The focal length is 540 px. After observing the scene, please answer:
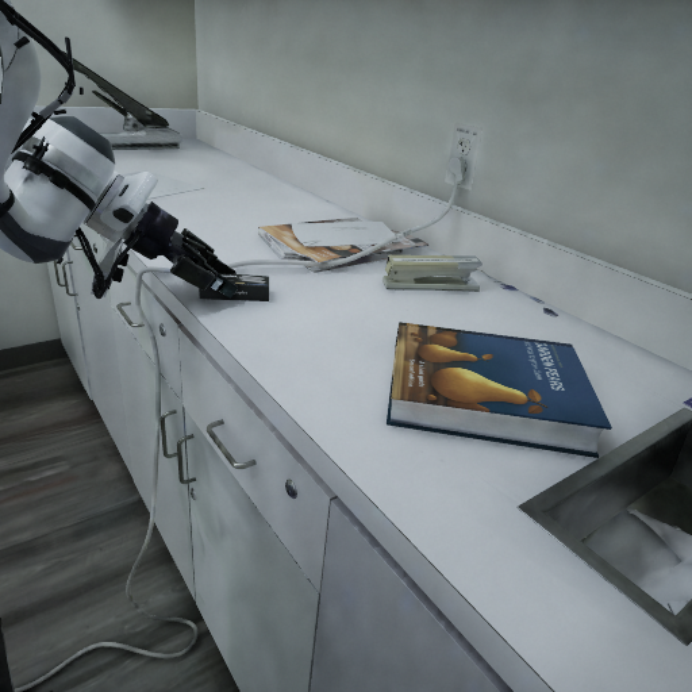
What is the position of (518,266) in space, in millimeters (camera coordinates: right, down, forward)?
(324, -149, 1020)

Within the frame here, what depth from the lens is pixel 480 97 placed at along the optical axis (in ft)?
3.387

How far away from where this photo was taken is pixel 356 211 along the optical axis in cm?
138.5

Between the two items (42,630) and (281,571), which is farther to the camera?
(42,630)

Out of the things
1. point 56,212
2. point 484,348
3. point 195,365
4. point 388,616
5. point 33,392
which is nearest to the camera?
point 388,616

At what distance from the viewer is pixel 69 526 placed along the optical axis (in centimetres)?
151.6

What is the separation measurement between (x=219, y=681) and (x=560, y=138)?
1.293m

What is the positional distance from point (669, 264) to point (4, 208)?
879 mm

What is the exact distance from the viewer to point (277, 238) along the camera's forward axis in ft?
3.541

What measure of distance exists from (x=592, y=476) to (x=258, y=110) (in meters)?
1.531

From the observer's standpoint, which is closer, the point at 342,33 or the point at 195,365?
the point at 195,365

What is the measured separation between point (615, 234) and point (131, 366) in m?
1.014

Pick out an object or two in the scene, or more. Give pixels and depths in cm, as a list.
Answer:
- cabinet door (246, 579): 88.7 cm
- hardcover book (553, 385): 64.7 cm
- magazine (288, 239): 108.1 cm

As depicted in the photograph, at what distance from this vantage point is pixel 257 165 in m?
1.752

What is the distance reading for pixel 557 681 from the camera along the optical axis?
1.255 ft

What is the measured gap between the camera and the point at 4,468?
5.524 feet

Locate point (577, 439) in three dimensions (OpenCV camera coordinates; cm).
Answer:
(26.0, 10.5, 60.9)

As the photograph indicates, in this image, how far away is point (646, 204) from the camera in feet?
2.727
